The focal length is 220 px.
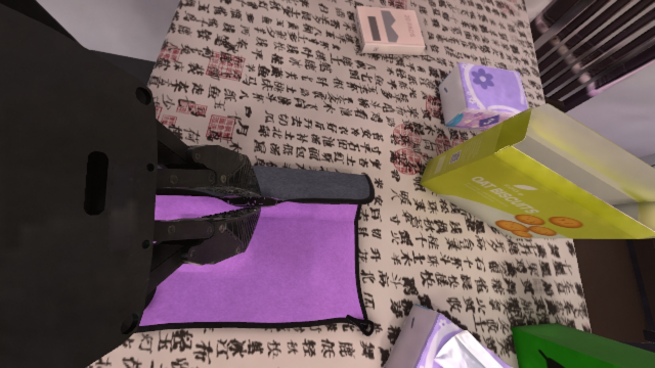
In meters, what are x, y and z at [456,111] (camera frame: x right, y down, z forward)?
(0.228, -0.127, 0.392)

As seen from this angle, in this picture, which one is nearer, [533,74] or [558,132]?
[558,132]

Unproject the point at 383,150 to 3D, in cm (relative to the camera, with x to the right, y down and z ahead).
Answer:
(9.7, -5.8, 38.6)

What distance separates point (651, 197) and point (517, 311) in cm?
22.5

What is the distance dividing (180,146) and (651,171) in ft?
1.360

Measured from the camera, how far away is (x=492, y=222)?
0.376 m

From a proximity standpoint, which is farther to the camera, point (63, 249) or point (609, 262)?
point (609, 262)

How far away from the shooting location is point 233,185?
146 mm

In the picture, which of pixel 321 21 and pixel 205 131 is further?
pixel 321 21

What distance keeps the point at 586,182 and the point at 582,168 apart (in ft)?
0.102

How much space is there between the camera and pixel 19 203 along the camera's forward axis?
0.044 meters

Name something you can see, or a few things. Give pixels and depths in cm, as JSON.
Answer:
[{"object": "purple tissue pack", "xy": [471, 107], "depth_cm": 36.9}, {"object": "yellow green snack box", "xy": [536, 149], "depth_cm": 27.2}]

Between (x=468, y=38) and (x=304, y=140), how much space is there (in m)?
0.460

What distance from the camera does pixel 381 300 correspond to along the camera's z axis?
32.2cm

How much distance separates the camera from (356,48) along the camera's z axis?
434 millimetres

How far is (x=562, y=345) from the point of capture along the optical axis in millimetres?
289

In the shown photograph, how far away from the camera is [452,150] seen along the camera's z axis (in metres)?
0.334

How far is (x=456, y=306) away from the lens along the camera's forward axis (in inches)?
13.43
